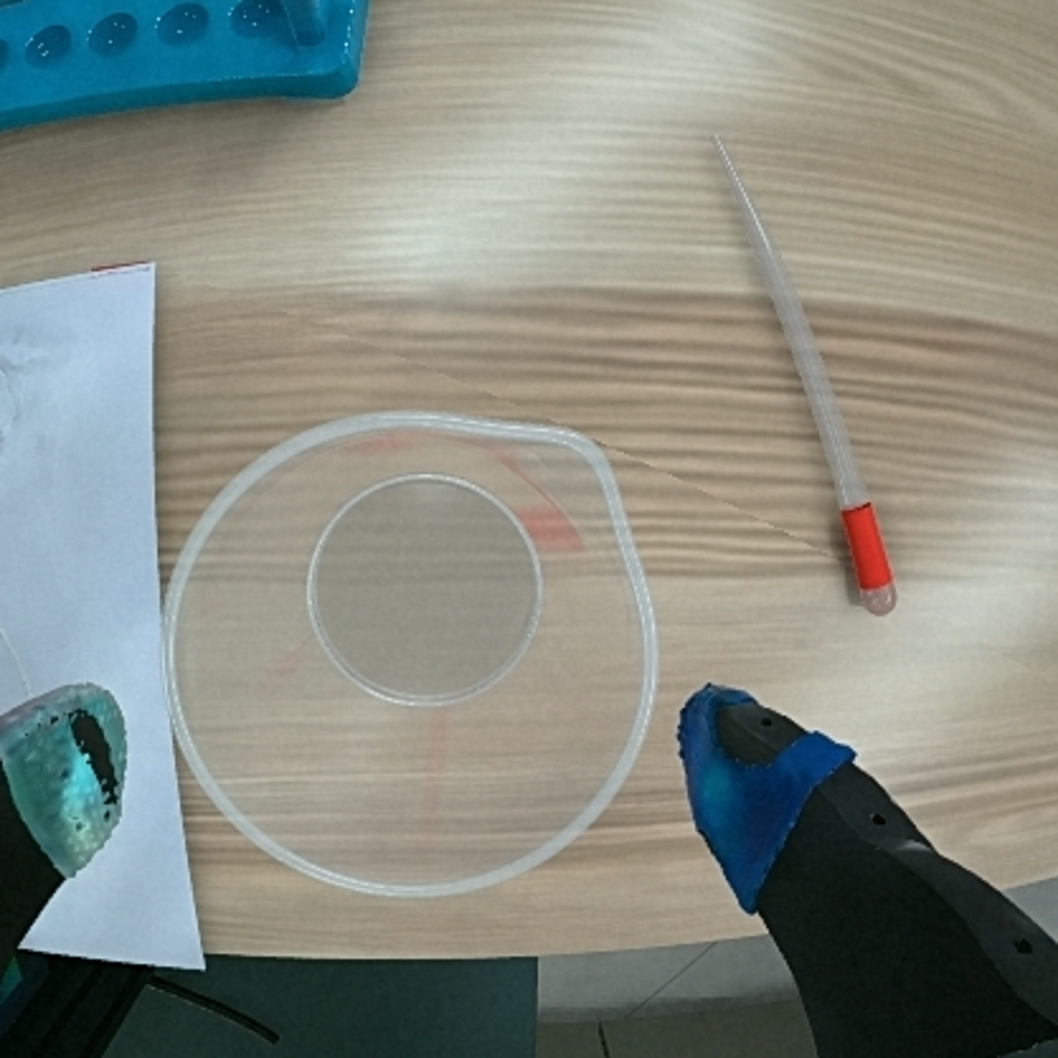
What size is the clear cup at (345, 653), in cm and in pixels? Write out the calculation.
True span ≈ 7.7 cm
Opposite edges: (159, 653), (659, 653)
Span in the image = 659 - 159 = 500 px
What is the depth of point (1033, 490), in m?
0.205
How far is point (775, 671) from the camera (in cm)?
21.4
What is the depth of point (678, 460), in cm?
20.5
